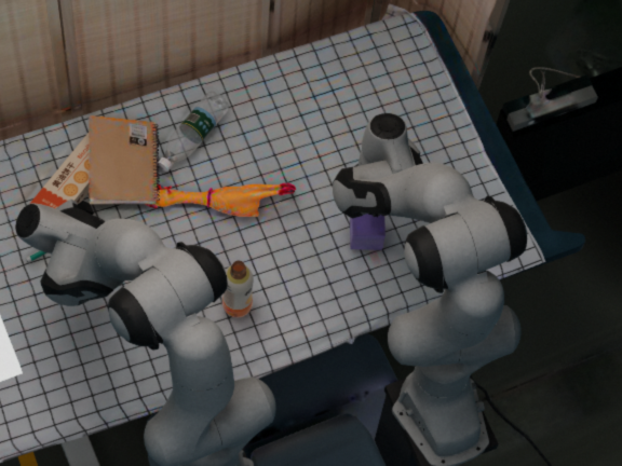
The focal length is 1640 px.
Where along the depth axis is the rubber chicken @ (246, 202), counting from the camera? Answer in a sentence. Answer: The rubber chicken @ (246, 202) lies at roughly 3.60m from the camera.
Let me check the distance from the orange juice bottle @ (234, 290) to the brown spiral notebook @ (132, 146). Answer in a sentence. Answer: As the crow flies, the orange juice bottle @ (234, 290) to the brown spiral notebook @ (132, 146) is 0.47m.
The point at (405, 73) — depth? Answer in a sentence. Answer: The camera sees the point at (405, 73) at a depth of 3.84m.
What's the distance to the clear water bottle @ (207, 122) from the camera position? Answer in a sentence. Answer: Looking through the camera, the clear water bottle @ (207, 122) is about 3.69m away.
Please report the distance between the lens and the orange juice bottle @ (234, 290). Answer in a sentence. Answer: The orange juice bottle @ (234, 290) has a depth from the camera of 3.40m.
